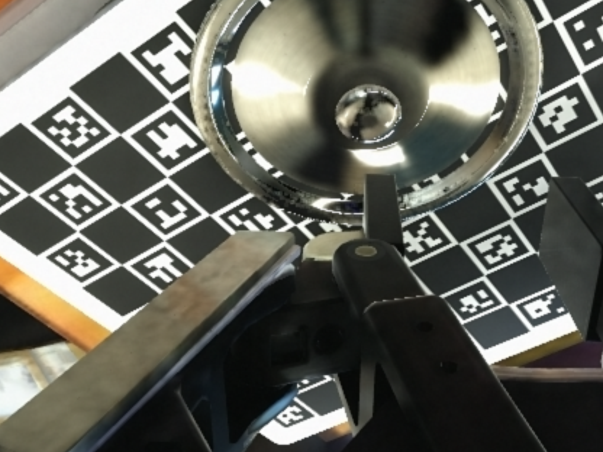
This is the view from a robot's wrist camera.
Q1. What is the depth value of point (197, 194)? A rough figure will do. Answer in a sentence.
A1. Along the camera's viewing axis, point (197, 194) is 23 cm out.

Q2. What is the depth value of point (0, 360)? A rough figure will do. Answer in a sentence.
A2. Along the camera's viewing axis, point (0, 360) is 126 cm out.

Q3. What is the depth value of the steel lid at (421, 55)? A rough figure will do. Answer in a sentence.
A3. Along the camera's viewing axis, the steel lid at (421, 55) is 19 cm out.

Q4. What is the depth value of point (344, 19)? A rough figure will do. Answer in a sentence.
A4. Along the camera's viewing axis, point (344, 19) is 18 cm out.

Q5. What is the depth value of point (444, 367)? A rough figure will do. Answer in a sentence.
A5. Along the camera's viewing axis, point (444, 367) is 9 cm out.

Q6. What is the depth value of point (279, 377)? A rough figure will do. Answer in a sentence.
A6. Along the camera's viewing axis, point (279, 377) is 12 cm out.

